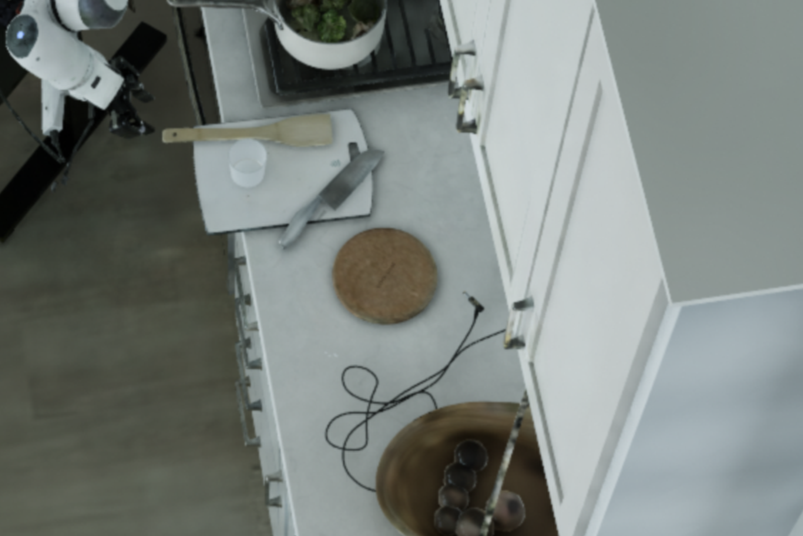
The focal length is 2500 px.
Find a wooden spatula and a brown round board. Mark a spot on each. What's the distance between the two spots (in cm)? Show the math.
Wooden spatula: pixel (302, 124), depth ≈ 444.4 cm
Brown round board: pixel (386, 290), depth ≈ 431.7 cm
Difference in the image plane ≈ 32.8 cm
Depth difference = 444.4 - 431.7 = 12.7 cm
Distance = sqrt(difference in the image plane^2 + depth difference^2) = sqrt(32.8^2 + 12.7^2) = 35.2 cm
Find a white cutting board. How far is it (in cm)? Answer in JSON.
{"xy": [275, 198], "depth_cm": 438.5}
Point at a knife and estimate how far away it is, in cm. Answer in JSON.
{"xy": [366, 161], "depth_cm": 442.3}
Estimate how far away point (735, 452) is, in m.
3.208
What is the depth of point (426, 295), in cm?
431.6
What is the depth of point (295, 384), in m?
4.242
